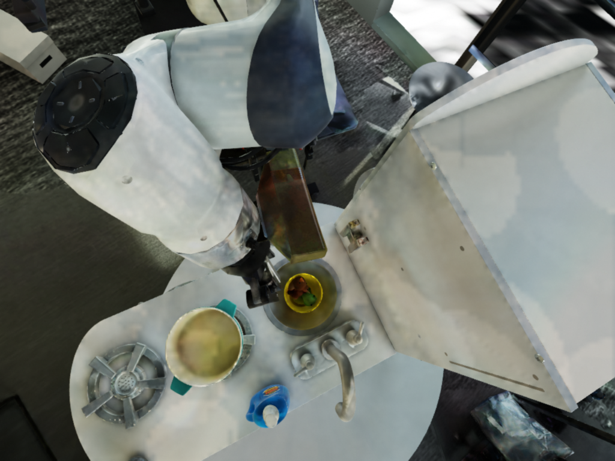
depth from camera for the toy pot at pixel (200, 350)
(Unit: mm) 550mm
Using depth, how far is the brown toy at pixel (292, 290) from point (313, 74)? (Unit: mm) 482mm
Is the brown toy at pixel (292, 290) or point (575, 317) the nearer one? point (575, 317)
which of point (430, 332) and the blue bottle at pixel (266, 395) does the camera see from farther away the blue bottle at pixel (266, 395)
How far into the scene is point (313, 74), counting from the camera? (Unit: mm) 209mm
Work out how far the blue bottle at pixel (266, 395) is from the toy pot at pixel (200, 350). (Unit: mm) 143mm
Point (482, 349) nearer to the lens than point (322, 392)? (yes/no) yes
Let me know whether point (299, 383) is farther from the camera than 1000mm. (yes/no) no
